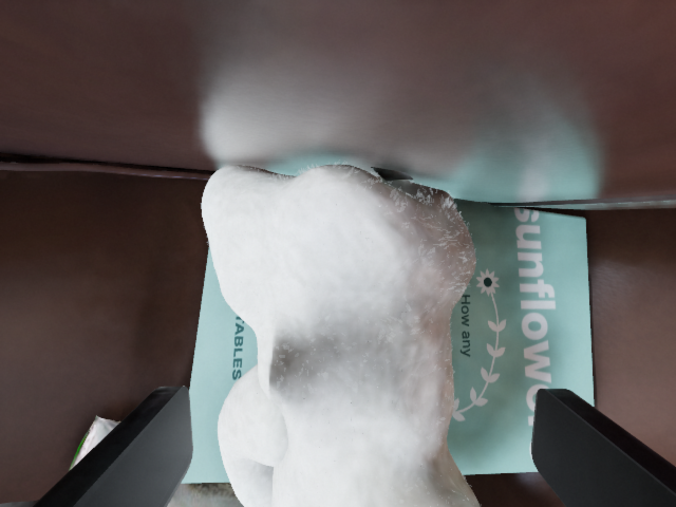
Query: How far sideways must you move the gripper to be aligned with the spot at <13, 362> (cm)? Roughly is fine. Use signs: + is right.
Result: -16
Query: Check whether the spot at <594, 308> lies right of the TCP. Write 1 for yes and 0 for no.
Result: 1
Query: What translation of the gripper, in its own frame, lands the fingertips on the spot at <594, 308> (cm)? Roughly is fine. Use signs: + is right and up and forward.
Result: (17, -1, 11)
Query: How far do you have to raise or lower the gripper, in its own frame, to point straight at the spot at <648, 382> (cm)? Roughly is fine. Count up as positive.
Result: -5
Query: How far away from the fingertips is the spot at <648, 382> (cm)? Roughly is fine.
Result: 21
